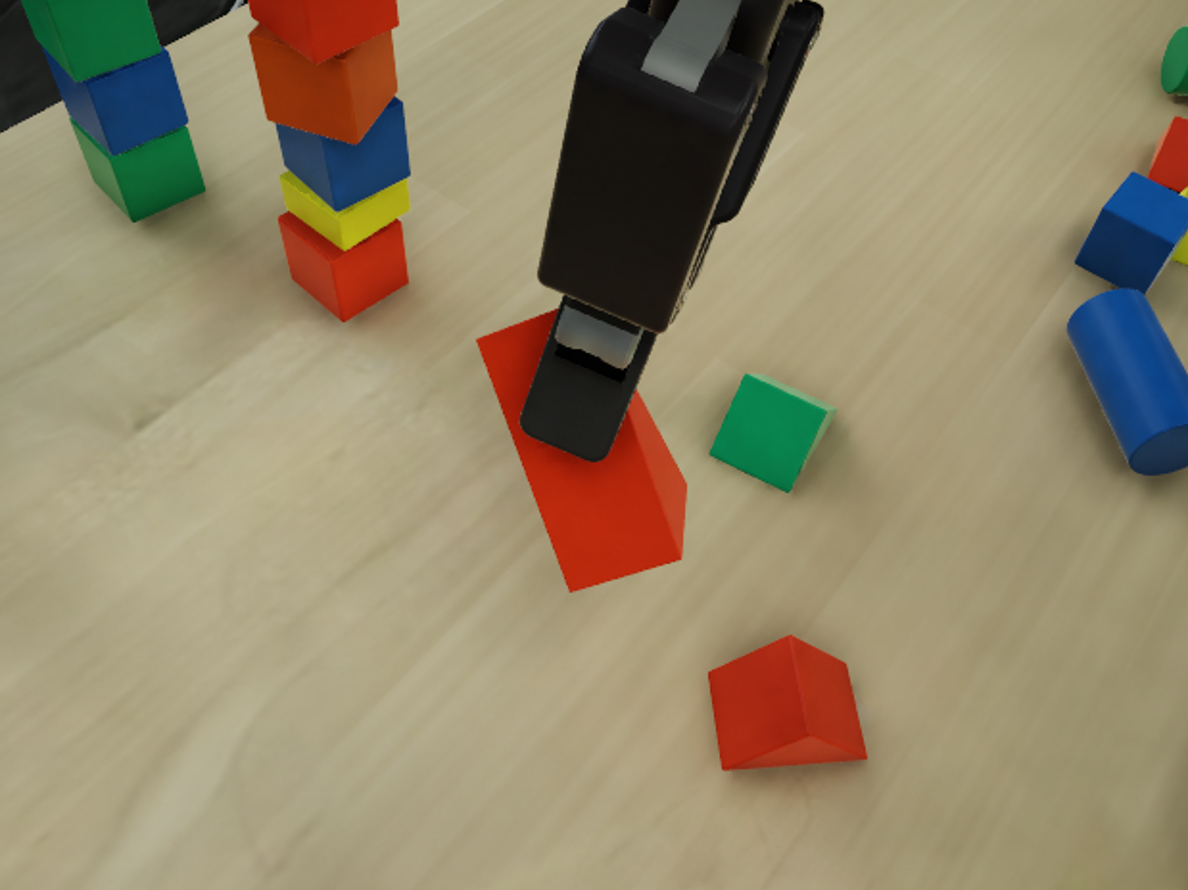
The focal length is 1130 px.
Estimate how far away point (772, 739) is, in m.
0.300
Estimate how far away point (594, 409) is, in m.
0.253
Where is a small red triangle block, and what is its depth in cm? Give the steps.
Position in the image: (762, 722)
Endpoints: (714, 713), (853, 693)
Size in pixels = sqrt((853 - 714)^2 + (713 - 693)^2) = 140 px
Real size: about 4.1 cm
Depth = focal length * real size / size in pixels = 1130 * 4.1 / 140 = 33.1 cm
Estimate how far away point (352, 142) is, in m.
0.333
